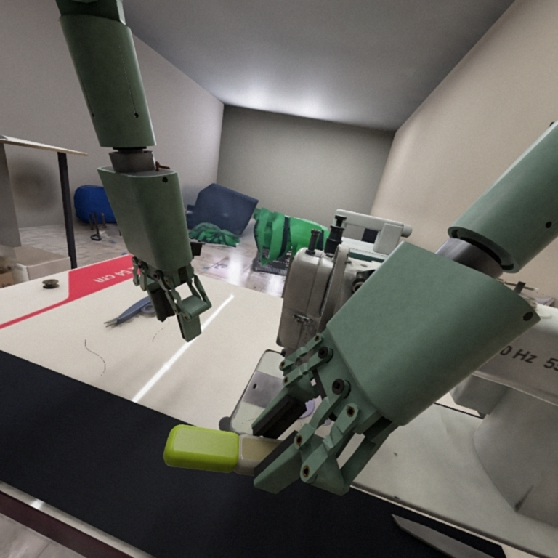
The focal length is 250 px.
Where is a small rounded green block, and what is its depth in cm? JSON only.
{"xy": [195, 449], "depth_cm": 19.0}
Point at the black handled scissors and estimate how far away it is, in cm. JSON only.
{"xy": [425, 535], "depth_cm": 23.9}
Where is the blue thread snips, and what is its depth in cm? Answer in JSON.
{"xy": [131, 314], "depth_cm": 47.0}
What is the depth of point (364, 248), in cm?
171.5
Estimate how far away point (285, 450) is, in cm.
18.1
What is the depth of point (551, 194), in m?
0.134
